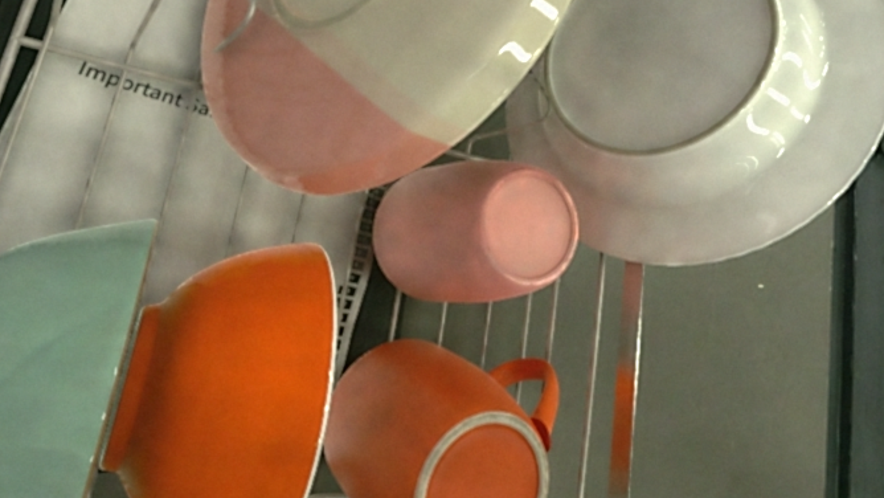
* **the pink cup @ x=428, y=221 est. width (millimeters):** 65
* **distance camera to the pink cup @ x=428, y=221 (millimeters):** 236
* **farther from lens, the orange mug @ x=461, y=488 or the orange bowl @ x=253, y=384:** orange mug
